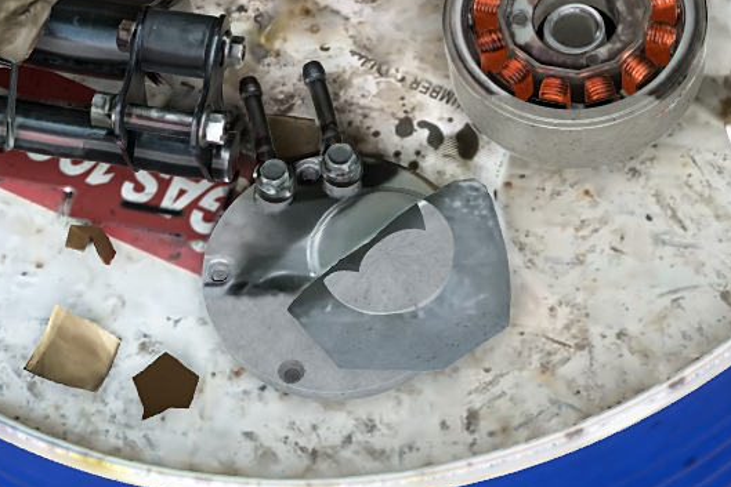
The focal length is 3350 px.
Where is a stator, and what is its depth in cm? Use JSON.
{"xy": [546, 33], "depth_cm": 147.4}
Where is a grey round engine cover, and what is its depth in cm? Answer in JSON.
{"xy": [248, 260], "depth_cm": 145.8}
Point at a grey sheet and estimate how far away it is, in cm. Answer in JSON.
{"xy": [471, 300], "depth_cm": 143.5}
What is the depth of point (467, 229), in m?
1.45
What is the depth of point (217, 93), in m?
1.46
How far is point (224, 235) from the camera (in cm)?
146.6
